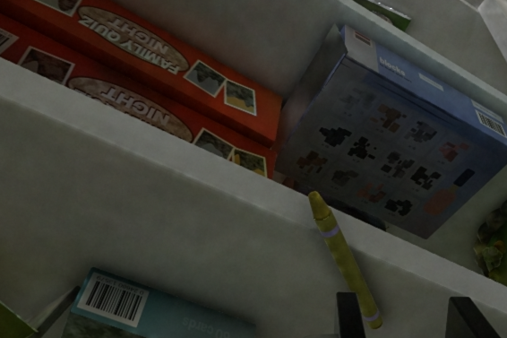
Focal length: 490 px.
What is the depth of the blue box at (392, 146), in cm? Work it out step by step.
True size ≈ 20.5 cm
Edge pixels: (294, 88), (474, 194)
Size in pixels = √((474 - 294)² + (194 - 88)²) = 209 px
Distance from the camera = focal length · true size / size in pixels = 490 · 20.5 / 209 = 48.1 cm
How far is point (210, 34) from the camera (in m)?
0.452
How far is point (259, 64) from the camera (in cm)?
46.9
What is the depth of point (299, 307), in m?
0.247
